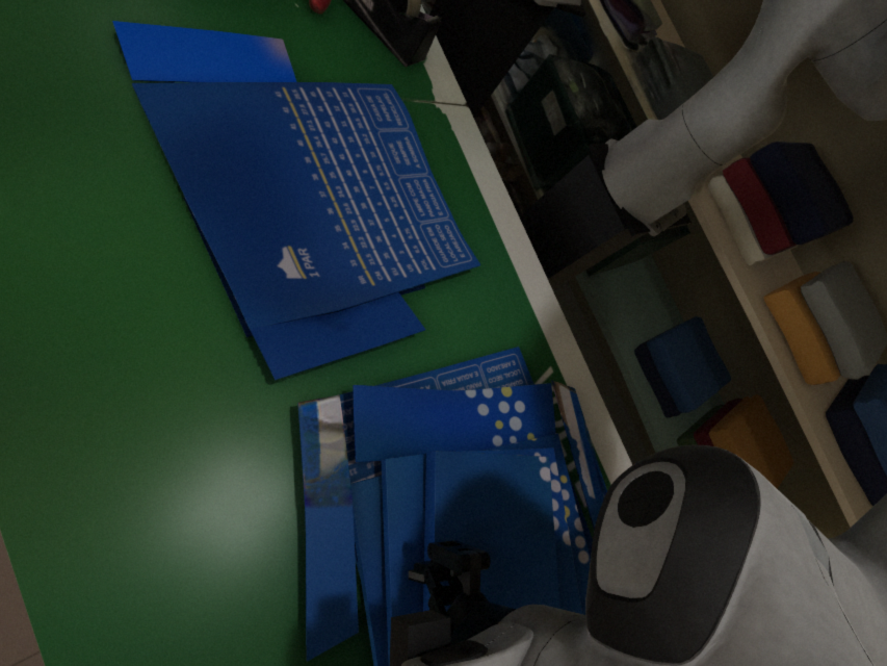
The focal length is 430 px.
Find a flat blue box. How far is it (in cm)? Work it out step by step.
Pixel: (266, 183)
Opposite edges: (242, 34), (383, 344)
Size in pixels = √((383 - 242)² + (344 - 34)²) = 341 px
Real size ≈ 40.7 cm
Depth = focal length · real size / size in pixels = 430 · 40.7 / 341 = 51.3 cm
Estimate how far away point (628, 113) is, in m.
1.549
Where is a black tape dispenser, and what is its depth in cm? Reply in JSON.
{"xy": [396, 25], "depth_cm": 64.9}
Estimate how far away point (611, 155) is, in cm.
71.5
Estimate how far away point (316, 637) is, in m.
0.356
